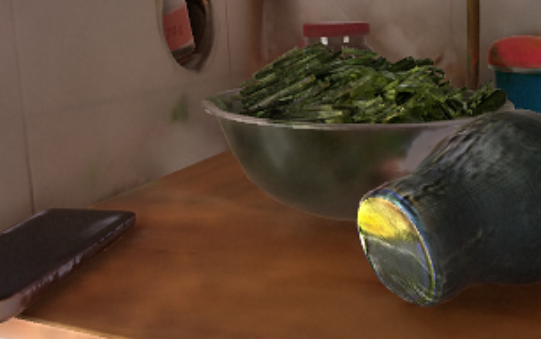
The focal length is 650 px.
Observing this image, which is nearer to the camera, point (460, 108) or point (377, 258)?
point (377, 258)

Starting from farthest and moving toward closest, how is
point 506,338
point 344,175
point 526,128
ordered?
point 344,175 → point 526,128 → point 506,338

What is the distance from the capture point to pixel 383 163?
41.4 cm

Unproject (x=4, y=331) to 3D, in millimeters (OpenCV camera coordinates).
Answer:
(-140, 84, 350)

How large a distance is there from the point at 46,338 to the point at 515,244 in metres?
0.237

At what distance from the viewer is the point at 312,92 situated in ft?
1.469

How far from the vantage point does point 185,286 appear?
14.57 inches

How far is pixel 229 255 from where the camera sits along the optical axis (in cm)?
41.6

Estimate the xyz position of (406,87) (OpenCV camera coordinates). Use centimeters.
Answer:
(9.5, -5.7, 45.0)

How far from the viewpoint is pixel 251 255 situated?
1.360 feet

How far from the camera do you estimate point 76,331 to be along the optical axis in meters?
0.326

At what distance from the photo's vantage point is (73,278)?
389mm

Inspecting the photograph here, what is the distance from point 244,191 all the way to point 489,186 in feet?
0.935

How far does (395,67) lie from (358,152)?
3.81 inches

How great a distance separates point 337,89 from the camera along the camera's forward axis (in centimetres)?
43.9

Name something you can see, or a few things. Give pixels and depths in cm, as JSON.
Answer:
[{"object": "dark green squash", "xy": [425, 221], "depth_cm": 29.9}, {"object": "black phone", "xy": [51, 233], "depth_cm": 43.5}]

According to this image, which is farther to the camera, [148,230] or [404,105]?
[148,230]

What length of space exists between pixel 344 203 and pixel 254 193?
0.136 m
